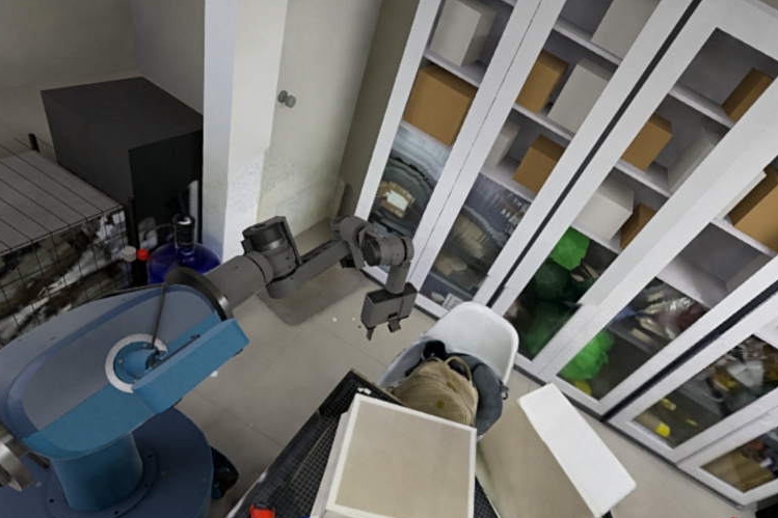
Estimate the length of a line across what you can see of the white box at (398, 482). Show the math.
Actual span ~ 33.4 cm
Endpoints: (328, 462), (473, 504)
Span in the image = sqrt((473 - 328)**2 + (504 - 462)**2) = 151 px
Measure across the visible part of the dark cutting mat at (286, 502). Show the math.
Actual span ~ 12.5 cm
Endpoints: (258, 479), (304, 517)
Span in the image = sqrt((304 - 258)**2 + (517 - 479)**2) = 60 px
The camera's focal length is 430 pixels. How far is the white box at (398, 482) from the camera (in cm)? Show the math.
Depth = focal length * actual span / span in the image = 430 * 33.4 / 151 = 95.1 cm
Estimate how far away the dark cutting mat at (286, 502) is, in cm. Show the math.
Depth = focal length * actual span / span in the image = 430 * 12.5 / 60 = 89.6 cm
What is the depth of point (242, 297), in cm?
90.7
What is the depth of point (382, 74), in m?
2.15
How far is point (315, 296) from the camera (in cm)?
231.1
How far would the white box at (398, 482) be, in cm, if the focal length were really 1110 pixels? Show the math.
Depth = focal length * actual span / span in the image = 1110 * 33.4 / 151 = 245.5 cm
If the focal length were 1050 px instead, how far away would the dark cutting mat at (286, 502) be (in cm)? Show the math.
Depth = focal length * actual span / span in the image = 1050 * 12.5 / 60 = 218.8 cm
